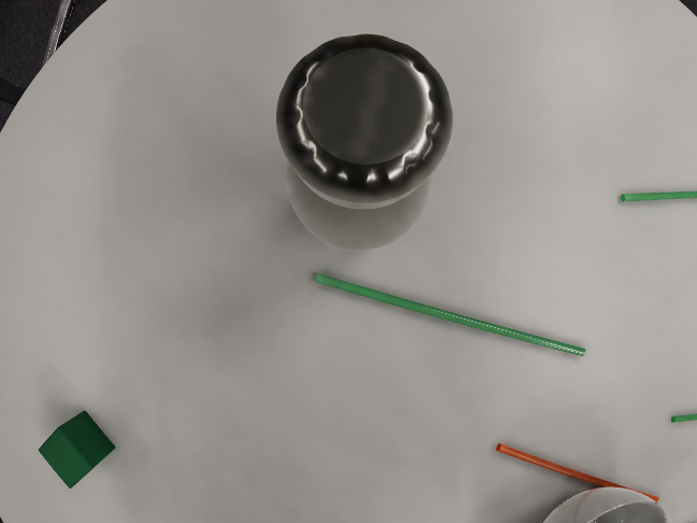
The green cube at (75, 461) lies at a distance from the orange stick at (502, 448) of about 39.3 cm.
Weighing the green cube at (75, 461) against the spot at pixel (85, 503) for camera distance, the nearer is the green cube at (75, 461).
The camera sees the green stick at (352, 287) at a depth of 33.7 cm.
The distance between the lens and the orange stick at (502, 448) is 34.2 cm.
